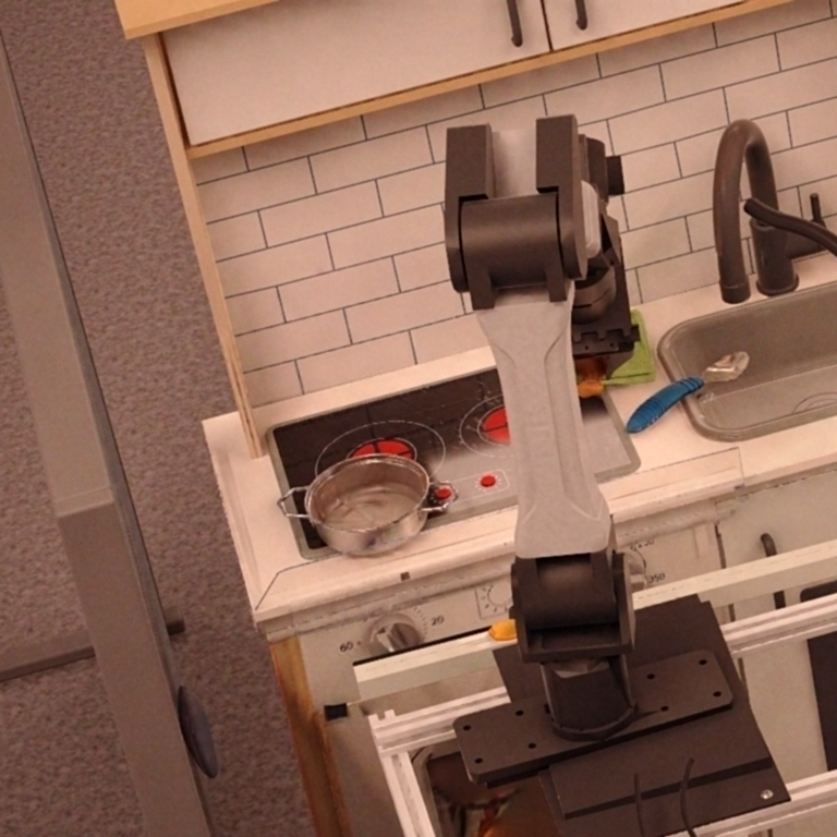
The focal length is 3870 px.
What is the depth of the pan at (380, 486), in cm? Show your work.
Real size ≈ 12.0 cm
Opposite edges: (297, 518), (444, 480)
Size in pixels = sqrt((444 - 297)^2 + (518 - 480)^2) = 152 px
Depth = focal length * real size / size in pixels = 3870 * 12.0 / 152 = 305.5 cm
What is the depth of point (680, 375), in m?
3.18
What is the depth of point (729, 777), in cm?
275.6
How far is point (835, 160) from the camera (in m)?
3.25
